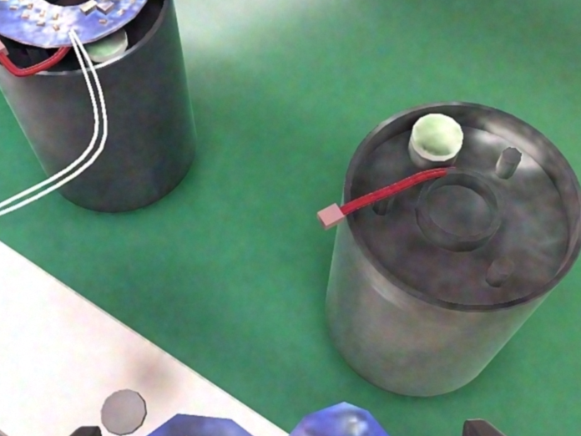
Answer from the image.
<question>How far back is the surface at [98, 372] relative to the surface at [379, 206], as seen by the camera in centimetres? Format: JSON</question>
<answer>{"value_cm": 5.3}</answer>
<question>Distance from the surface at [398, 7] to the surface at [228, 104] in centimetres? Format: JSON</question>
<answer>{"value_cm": 8.7}</answer>
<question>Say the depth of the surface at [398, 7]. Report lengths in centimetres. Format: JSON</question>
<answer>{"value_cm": 31.8}</answer>
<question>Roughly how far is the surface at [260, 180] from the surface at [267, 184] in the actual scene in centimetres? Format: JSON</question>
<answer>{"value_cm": 0.3}</answer>
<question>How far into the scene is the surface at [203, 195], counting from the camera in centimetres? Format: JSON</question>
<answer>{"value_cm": 27.5}</answer>
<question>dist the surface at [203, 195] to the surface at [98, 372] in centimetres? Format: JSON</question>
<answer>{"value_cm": 7.4}</answer>
